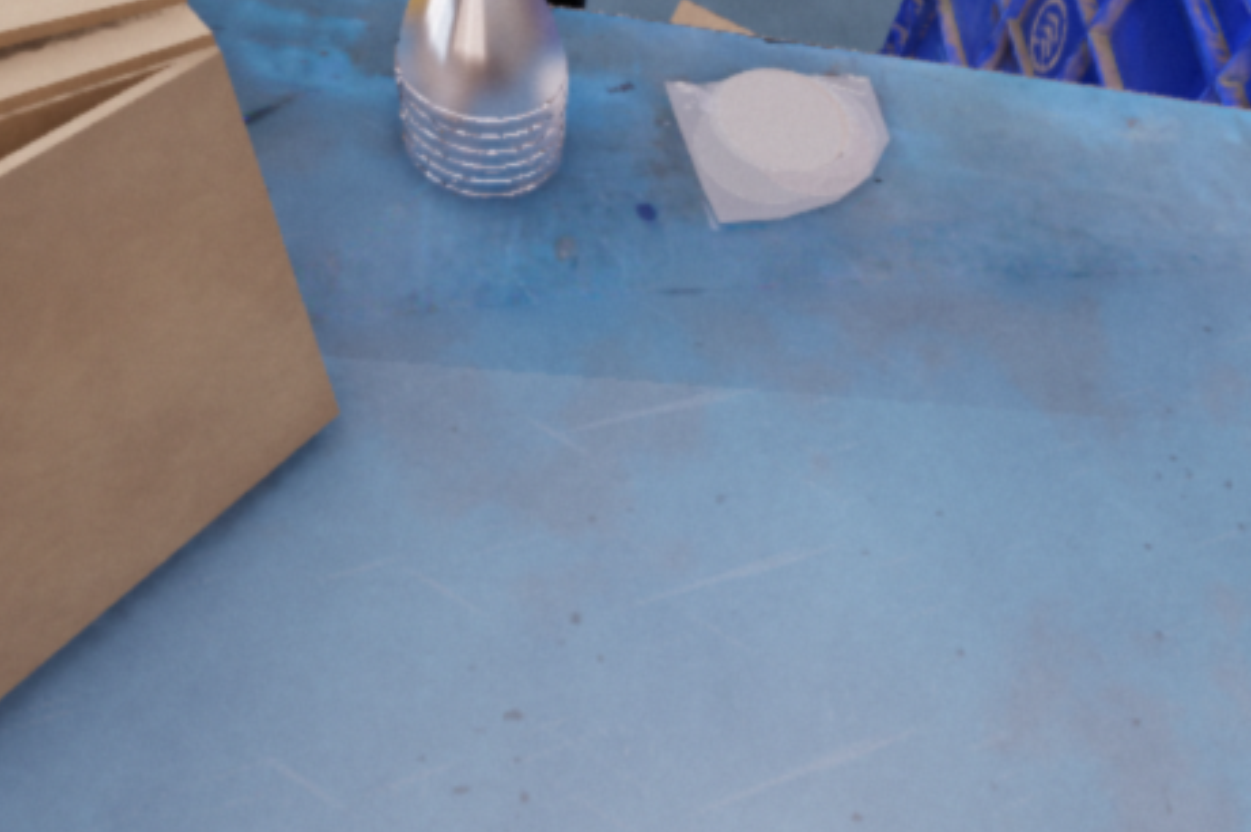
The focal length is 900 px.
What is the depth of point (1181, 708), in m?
0.36
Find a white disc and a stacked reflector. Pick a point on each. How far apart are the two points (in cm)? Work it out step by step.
White disc: at (798, 134), depth ≈ 44.1 cm
Stacked reflector: at (518, 63), depth ≈ 35.3 cm
Gap across the image ≈ 12.0 cm
Depth gap = 44.1 - 35.3 = 8.8 cm
Total distance = √(gap across the image² + depth gap²) = √(12.0² + 8.8²) = 14.9 cm
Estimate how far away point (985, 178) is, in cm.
47.0
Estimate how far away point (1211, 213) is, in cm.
49.0
